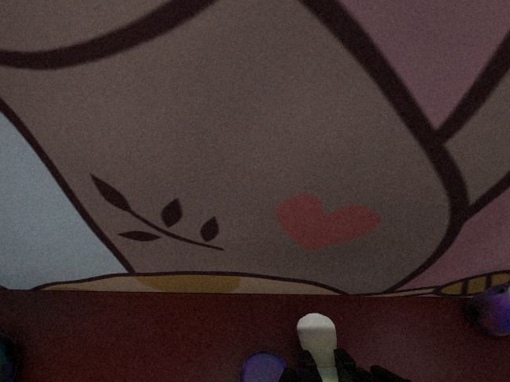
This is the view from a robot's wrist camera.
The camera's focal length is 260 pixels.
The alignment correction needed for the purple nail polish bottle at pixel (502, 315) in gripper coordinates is 5.6 inches to the right and 1.0 inches up.
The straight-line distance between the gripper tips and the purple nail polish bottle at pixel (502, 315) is 5.8 inches.
